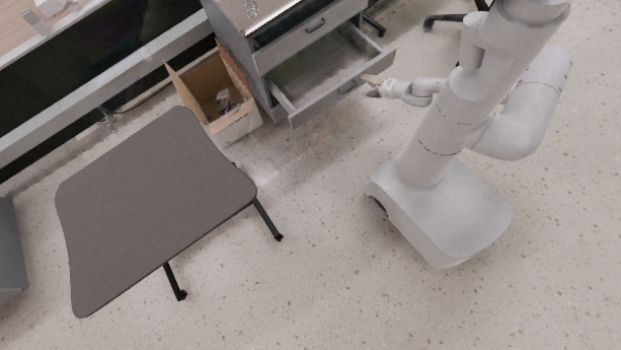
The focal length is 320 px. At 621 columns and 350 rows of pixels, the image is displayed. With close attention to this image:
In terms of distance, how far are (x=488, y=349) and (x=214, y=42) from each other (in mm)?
2199

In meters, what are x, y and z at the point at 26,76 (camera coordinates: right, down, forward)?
(-1.545, -0.524, 1.383)

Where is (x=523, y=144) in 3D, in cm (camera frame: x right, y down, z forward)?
(56.1, -10.0, 103.9)

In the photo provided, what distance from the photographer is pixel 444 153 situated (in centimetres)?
119.6

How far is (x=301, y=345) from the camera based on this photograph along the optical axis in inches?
65.22

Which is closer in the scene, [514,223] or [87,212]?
[87,212]

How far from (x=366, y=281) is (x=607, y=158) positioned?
4.263 ft

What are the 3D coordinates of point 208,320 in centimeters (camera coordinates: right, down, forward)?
(-56.2, 74.0, 168.4)

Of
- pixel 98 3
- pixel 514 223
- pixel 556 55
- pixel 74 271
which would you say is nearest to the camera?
pixel 74 271

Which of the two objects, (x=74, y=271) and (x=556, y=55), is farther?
(x=556, y=55)

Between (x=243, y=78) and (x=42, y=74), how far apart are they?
1.132m

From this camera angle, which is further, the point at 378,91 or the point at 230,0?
the point at 378,91

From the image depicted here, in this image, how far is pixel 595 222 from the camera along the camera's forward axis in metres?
1.807

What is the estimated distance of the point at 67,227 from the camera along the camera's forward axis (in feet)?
3.377

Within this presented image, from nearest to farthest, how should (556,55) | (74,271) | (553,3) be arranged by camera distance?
(553,3) < (74,271) < (556,55)

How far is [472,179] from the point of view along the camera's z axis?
61.95 inches

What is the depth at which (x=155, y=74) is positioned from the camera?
194.5 cm

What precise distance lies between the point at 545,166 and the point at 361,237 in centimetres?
96.8

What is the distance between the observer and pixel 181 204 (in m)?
1.048

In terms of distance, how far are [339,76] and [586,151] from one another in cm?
125.5

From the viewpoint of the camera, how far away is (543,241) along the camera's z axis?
1.785m

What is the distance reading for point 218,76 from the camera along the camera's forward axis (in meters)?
1.941

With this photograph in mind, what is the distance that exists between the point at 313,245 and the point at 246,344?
58.3 cm
